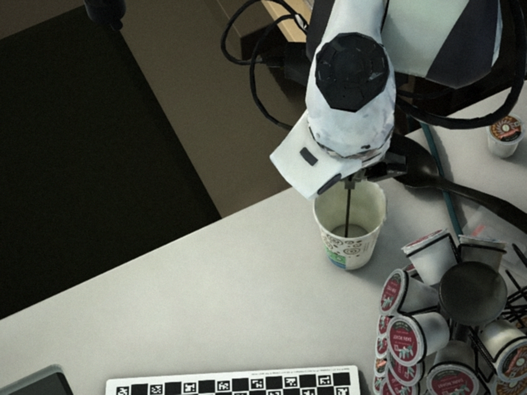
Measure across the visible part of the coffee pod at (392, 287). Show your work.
Real size ≈ 4.9 cm
Edges: (389, 316), (394, 270)
Size in pixels = √((394 − 389)² + (316 − 270)²) = 46 px
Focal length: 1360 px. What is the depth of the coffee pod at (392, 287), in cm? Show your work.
Depth = focal length × real size ÷ size in pixels = 1360 × 4.9 ÷ 46 = 144.9 cm
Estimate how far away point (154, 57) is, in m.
2.898
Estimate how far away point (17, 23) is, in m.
2.956
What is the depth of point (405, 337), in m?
1.289
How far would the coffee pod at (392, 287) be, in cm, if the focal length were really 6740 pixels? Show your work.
Depth = focal length × real size ÷ size in pixels = 6740 × 4.9 ÷ 46 = 718.0 cm
